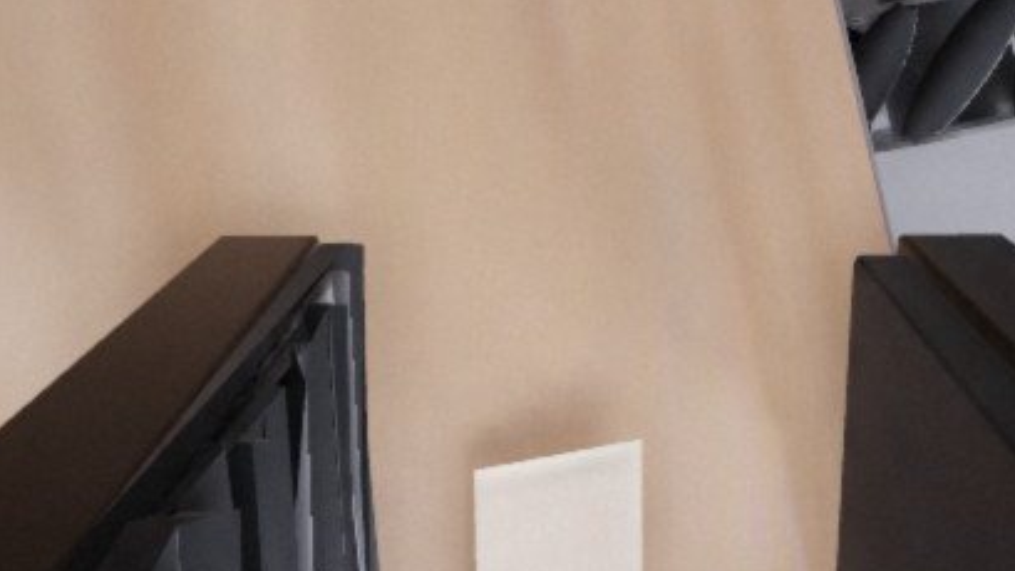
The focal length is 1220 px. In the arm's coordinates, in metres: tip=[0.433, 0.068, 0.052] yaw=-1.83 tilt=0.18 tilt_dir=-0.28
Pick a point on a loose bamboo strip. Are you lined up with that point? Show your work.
Loose bamboo strip: pixel (579, 544)
Spot straight below the gripper: (598, 396)
Offset right in the image ≈ -0.002 m
Offset up in the image ≈ -0.012 m
Image right, in the arm's axes = (cos(yaw), sin(yaw)) = (cos(-1.83), sin(-1.83)) = (-0.256, -0.967)
Image up, in the arm's axes = (-sin(yaw), cos(yaw)) = (0.967, -0.256)
Move = offset right × image right + offset up × image up = -0.002 × (-0.256, -0.967) + (-0.012) × (0.967, -0.256) = (-0.011, 0.005) m
Target = tip + move = (0.433, 0.068) + (-0.011, 0.005) = (0.422, 0.073) m
Length of the move = √((-0.011)² + 0.005²) = 0.012 m
Lined up (within 0.02 m)? 0.012 < 0.02, so yes
